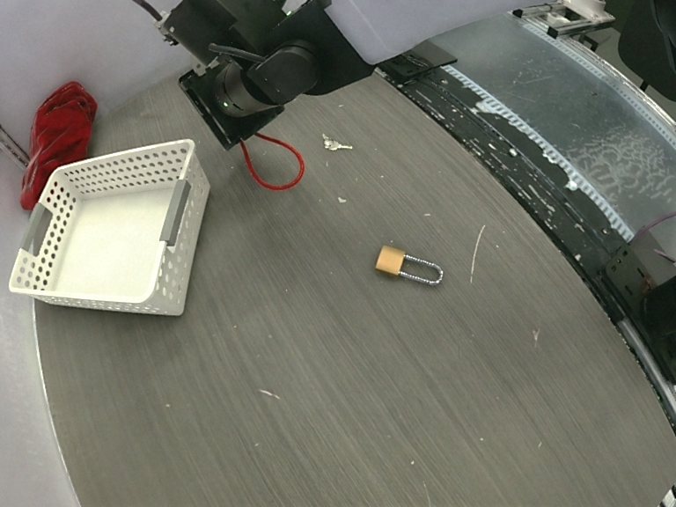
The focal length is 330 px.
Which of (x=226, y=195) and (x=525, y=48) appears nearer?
(x=226, y=195)

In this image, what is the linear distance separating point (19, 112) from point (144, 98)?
30.2 cm

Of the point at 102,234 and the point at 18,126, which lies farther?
the point at 18,126

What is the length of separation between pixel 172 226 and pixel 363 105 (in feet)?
1.117

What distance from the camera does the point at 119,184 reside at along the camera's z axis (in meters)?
0.432

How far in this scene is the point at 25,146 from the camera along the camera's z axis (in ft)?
1.635

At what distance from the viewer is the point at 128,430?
30.2cm

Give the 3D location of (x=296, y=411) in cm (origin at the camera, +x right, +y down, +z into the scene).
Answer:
(-4.2, 15.8, 30.8)

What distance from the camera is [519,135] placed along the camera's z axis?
43.4 cm

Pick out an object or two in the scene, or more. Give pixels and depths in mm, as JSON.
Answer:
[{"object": "white plastic basket", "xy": [127, 262], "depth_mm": 397}, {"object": "red cable lock", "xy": [300, 162], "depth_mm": 379}, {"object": "brass padlock", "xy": [385, 266], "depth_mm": 355}]

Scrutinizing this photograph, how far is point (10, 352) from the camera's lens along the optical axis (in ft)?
1.027

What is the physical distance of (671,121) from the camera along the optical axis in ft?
1.510

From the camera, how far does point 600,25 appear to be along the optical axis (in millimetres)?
620

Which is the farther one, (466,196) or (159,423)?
(466,196)

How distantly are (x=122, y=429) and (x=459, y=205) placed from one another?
0.496m

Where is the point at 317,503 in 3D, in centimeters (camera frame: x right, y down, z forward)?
(-2.0, 24.5, 26.4)

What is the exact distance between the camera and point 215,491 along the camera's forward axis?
27.2cm

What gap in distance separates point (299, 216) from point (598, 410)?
0.429 m
